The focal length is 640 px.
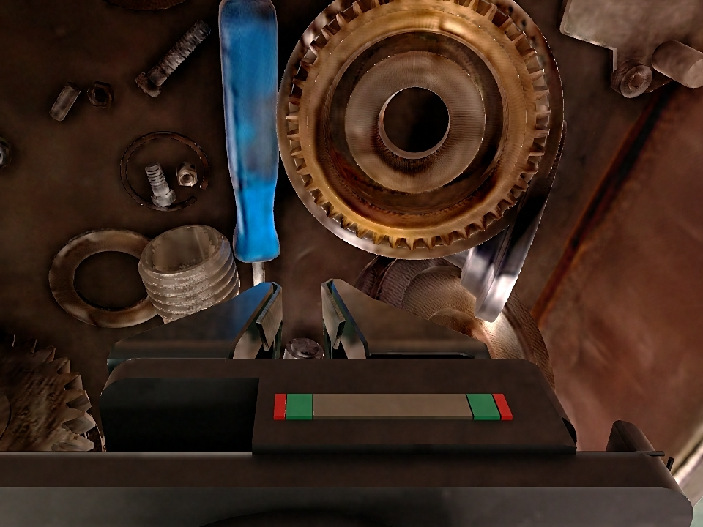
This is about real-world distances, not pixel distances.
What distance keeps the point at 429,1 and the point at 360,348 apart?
12.9 cm

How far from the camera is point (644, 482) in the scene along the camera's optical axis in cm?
8.3

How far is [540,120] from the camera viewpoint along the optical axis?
8.05 inches

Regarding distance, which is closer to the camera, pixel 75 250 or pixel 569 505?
pixel 569 505

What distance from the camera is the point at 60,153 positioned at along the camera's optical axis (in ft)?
0.737

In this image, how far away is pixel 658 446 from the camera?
267mm

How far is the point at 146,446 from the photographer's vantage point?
102 mm

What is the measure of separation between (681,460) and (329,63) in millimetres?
202

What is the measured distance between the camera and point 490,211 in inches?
8.33

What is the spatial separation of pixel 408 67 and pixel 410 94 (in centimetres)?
4.0

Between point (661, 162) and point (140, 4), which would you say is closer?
point (140, 4)

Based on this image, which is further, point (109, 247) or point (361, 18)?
point (109, 247)

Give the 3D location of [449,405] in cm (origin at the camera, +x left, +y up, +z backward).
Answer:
(-1.4, -2.0, -9.2)

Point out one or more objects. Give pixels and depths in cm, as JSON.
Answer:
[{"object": "metal ring", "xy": [64, 284], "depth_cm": 25.2}, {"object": "synchro hub gear", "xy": [490, 158], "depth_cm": 21.6}, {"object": "blue handled screwdriver", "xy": [253, 152], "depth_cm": 22.2}]

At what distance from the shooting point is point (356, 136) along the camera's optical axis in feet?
0.698

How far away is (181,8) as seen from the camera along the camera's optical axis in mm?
207

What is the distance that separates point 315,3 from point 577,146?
0.423ft

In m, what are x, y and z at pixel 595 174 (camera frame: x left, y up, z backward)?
(-0.107, 0.039, -0.288)
